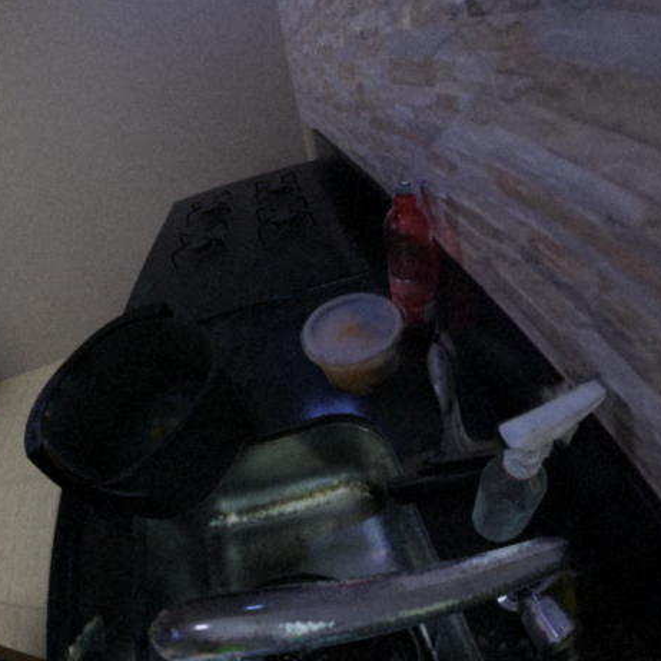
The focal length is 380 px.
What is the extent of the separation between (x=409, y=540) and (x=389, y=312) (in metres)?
0.289

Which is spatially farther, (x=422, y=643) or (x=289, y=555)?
(x=289, y=555)

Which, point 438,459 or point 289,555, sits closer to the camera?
point 438,459

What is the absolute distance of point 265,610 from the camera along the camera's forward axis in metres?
0.074

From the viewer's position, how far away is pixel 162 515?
0.347 meters

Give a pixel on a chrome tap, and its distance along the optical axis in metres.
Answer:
(319, 604), 0.078 metres

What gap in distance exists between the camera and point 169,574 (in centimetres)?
37.7

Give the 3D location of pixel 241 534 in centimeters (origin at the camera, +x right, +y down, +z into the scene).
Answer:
(-13.7, 29.9, 49.6)

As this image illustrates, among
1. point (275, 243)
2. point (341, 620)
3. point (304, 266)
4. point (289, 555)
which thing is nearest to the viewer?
point (341, 620)

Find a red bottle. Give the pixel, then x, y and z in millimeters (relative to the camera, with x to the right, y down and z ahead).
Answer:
[401, 253], at (79, -86, 414)

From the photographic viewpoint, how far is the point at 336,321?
1.503 feet

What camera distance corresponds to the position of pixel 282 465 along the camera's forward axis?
1.582 feet

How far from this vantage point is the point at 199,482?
1.167ft

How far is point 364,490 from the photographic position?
51.0 centimetres

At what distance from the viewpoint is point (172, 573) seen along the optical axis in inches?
15.13

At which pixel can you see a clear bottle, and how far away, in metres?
(494, 515), 0.249 metres

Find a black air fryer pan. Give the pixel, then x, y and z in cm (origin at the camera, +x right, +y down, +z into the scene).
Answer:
[145, 411], at (-25.9, 11.4, 48.0)

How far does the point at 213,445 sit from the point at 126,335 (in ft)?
0.693

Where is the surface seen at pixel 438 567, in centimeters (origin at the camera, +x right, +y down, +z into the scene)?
(3.3, 7.8, 10.4)

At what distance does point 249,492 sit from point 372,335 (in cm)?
29.3

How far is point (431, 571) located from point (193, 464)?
29.9 cm
